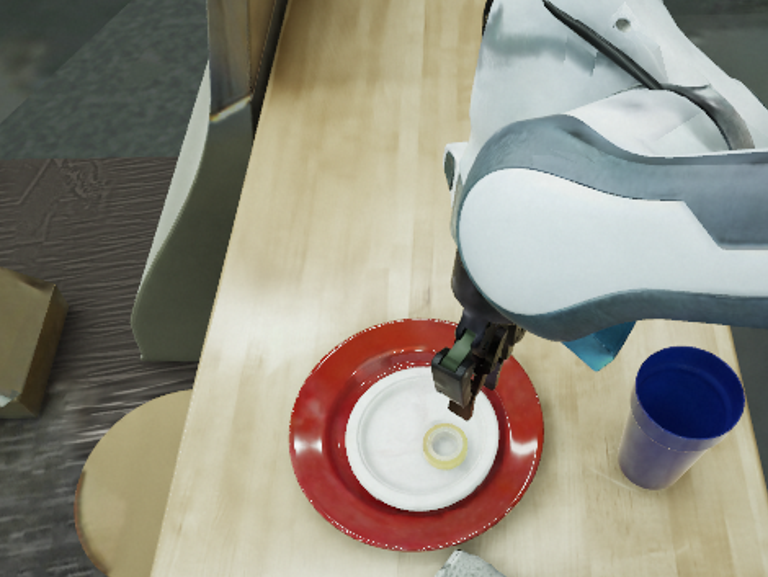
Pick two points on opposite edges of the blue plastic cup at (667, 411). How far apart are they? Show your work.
Real size: about 8.5 cm
Edges: (635, 379), (707, 451)
Apparent size = sqrt((707 - 635)^2 + (451 - 379)^2) = 102 px
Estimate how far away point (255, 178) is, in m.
0.943
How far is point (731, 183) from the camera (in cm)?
23.9
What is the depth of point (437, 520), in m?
0.673
